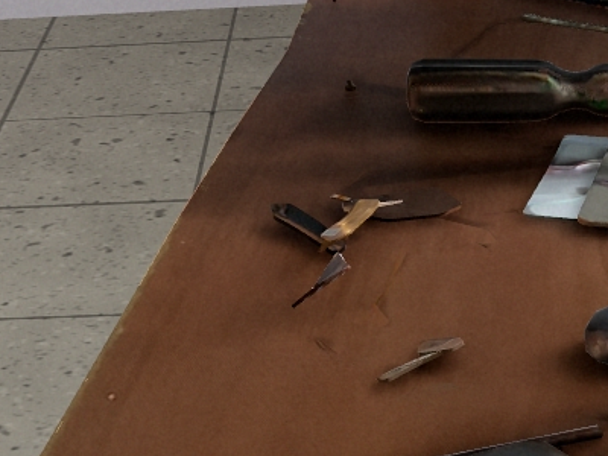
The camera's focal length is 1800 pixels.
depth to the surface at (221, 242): 571 mm
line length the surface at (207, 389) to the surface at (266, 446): 34 mm
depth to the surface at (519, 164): 612 mm
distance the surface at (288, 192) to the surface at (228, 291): 72 mm
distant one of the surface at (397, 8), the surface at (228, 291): The surface at (397, 8)
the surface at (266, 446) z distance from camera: 460 mm
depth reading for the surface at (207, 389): 487 mm
